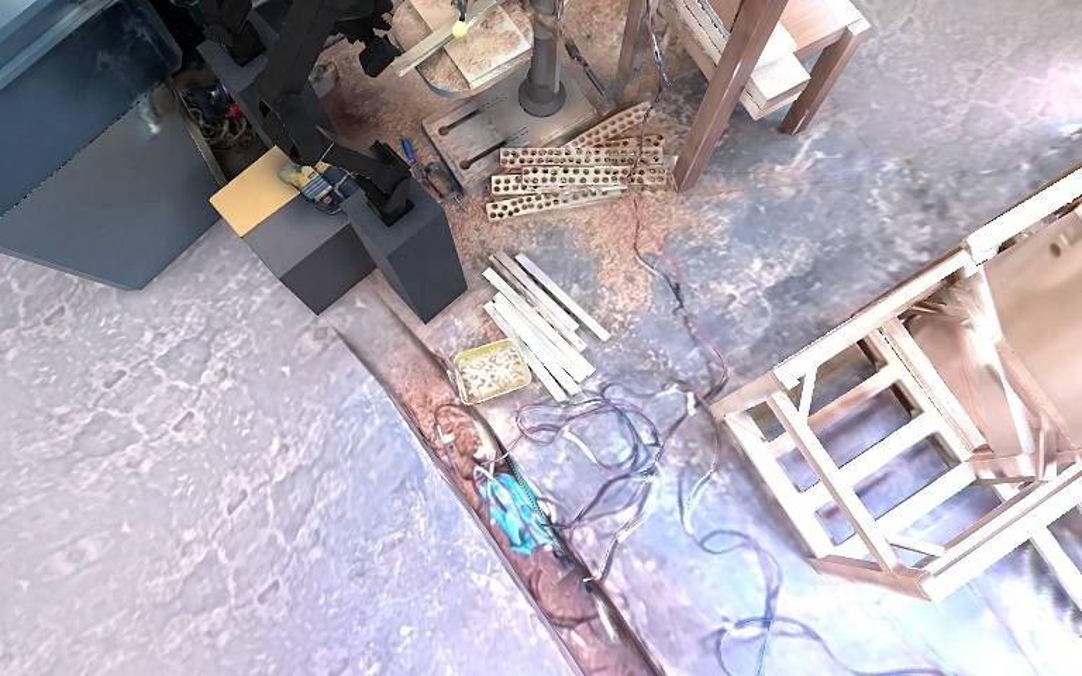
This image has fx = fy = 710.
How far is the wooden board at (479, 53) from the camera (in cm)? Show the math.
Actual span ≈ 15.2 cm
Opposite edges: (456, 69), (518, 28)
Span in the image = √((518 - 456)² + (69 - 28)²) = 74 px
Distance = focal length · actual span / span in the image = 710 · 15.2 / 74 = 145.8 cm
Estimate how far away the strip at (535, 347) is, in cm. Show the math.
Actual span ≈ 30.0 cm
Opposite edges: (495, 302), (577, 394)
Span in the image = √((577 - 495)² + (394 - 302)²) = 123 px
Distance = focal length · actual span / span in the image = 710 · 30.0 / 123 = 173.2 cm
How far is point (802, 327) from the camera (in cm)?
176.7
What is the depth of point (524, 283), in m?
1.751
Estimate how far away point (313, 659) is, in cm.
157.2
